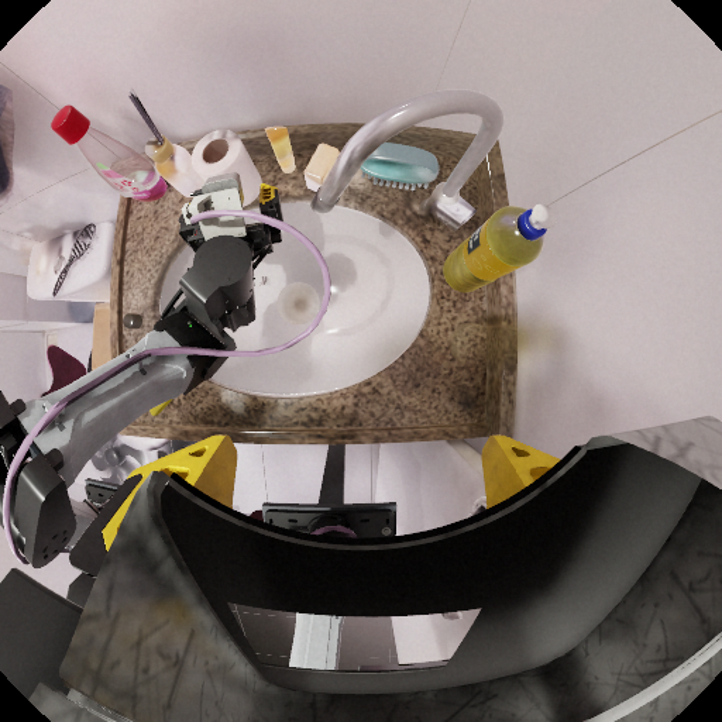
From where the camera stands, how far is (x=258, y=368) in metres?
0.544

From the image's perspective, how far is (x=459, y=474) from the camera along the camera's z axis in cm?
42.6

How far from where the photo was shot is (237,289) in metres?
0.289

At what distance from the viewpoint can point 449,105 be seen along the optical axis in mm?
163

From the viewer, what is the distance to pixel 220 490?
3.96 inches

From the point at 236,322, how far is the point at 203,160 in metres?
0.212

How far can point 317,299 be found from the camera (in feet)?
1.937

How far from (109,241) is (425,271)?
0.708 metres

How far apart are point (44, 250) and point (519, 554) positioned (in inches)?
42.44

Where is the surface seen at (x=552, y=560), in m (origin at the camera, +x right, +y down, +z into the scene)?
(0.013, 0.013, 0.016)

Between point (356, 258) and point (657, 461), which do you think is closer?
point (657, 461)

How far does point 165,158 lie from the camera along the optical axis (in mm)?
315

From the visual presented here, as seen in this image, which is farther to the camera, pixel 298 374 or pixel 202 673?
pixel 298 374

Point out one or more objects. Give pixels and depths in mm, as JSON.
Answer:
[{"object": "teal scrub brush", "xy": [398, 158], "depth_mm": 382}, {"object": "pink cleaner bottle", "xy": [96, 147], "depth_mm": 251}, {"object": "reed diffuser bottle", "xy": [164, 158], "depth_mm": 314}, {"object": "white toilet tank", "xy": [88, 284], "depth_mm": 578}, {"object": "yellow detergent bottle", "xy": [475, 253], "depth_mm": 315}, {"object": "silver tap handle", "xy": [453, 212], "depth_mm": 375}]

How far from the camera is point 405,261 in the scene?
0.507m

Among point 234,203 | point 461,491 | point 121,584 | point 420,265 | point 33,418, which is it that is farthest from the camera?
point 420,265

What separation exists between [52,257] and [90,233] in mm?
178

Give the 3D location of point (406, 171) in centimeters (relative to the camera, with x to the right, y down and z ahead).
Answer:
(6.5, -26.8, 40.7)
